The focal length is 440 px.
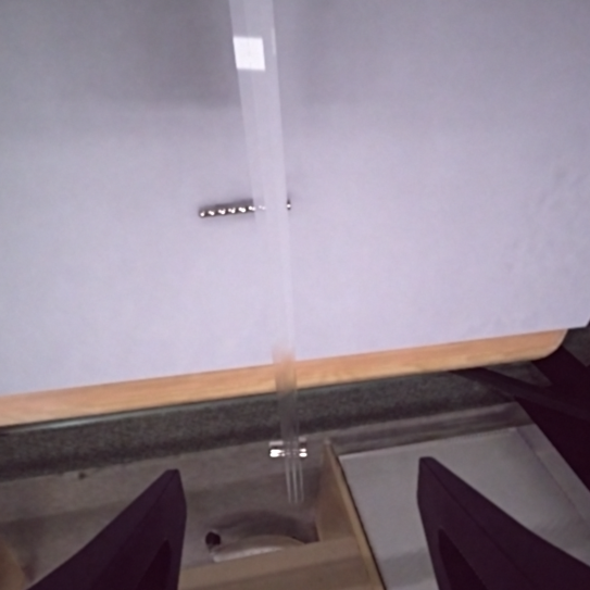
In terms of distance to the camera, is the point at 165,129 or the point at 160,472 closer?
the point at 165,129

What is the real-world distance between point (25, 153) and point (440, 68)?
29.4cm

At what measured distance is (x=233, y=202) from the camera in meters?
0.338

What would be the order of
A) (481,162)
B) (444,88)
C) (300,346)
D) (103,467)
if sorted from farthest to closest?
(103,467), (300,346), (481,162), (444,88)

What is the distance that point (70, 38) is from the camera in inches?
10.15

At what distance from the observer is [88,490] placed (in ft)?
4.743

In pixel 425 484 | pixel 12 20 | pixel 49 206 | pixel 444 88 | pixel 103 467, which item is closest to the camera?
pixel 425 484

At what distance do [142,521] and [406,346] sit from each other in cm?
42.2

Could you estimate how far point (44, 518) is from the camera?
1.476 meters

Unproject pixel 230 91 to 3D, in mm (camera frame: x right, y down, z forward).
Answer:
(-44, -137, 295)

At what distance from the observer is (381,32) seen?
297 millimetres

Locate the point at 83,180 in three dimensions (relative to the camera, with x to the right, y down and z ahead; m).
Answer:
(-0.150, -0.081, 0.303)

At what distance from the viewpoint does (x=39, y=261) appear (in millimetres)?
328

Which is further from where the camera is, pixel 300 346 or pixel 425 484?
pixel 300 346

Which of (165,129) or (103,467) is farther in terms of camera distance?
(103,467)

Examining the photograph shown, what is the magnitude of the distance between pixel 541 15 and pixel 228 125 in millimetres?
232

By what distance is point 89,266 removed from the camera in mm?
340

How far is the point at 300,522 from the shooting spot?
1.862 meters

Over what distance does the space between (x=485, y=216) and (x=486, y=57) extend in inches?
5.19

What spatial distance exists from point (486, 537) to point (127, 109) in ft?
0.999

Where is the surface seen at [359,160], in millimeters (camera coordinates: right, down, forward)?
(49, -105, 343)

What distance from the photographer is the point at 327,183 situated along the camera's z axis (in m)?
0.348

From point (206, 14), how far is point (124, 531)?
0.290 meters
